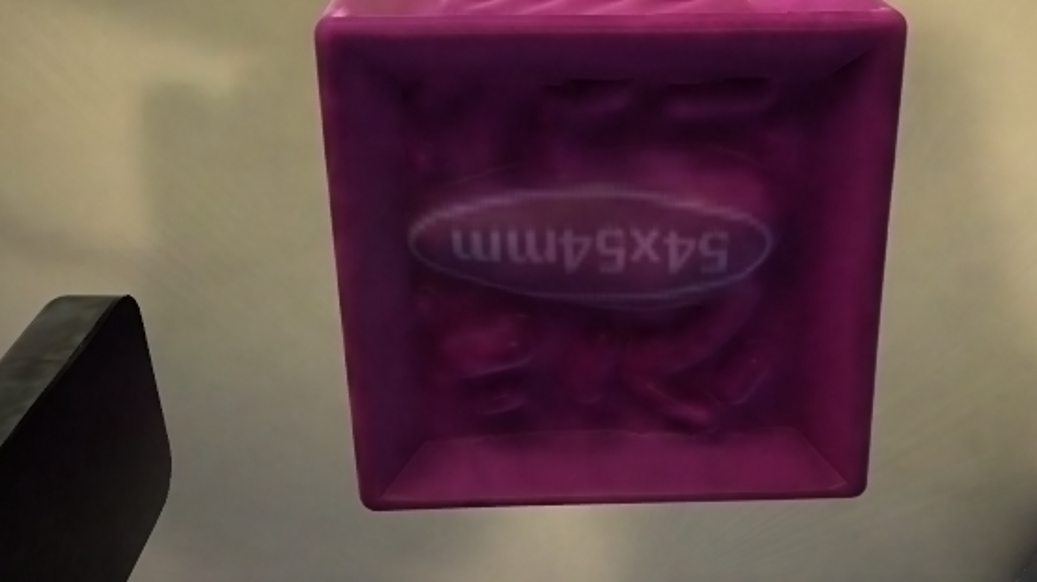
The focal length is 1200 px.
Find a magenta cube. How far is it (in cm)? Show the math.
Location: (588, 334)
Edges: (332, 222), (889, 210)
Size in the image = sqrt((889 - 332)^2 + (222 - 210)^2) = 557 px
True size ≈ 5.4 cm
Distance from the camera = focal length * true size / size in the image = 1200 * 5.4 / 557 = 11.6 cm
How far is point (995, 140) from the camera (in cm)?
35.0
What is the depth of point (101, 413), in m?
0.098
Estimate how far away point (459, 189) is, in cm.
11.8
